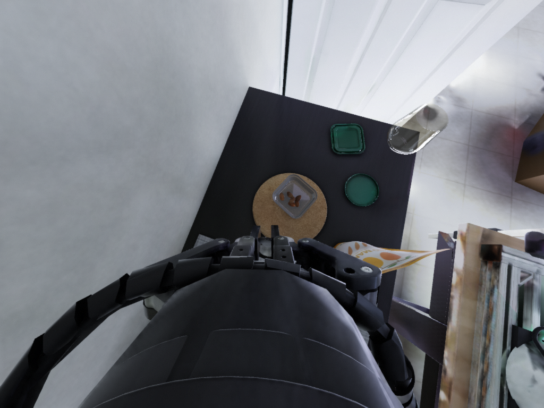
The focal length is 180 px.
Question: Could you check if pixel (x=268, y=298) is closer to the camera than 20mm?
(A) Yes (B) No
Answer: B

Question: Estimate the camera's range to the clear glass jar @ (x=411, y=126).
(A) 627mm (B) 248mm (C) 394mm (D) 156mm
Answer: C

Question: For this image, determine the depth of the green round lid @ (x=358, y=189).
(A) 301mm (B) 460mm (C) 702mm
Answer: B

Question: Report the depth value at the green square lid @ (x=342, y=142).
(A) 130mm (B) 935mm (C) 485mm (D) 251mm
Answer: C

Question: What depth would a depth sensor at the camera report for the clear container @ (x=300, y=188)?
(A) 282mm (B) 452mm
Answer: B

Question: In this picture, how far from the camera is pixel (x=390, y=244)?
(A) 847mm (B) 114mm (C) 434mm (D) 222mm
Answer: C

